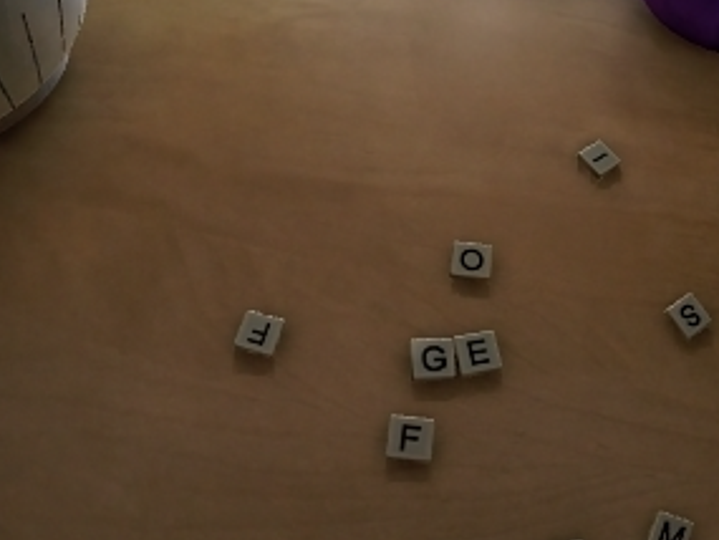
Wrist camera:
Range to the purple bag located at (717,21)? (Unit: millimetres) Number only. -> 336
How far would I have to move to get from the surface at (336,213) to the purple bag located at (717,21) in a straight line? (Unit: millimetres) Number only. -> 292
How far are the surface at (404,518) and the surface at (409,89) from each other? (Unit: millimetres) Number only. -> 231
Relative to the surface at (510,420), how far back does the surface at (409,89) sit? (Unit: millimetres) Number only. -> 90
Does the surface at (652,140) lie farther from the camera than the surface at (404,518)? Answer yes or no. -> yes
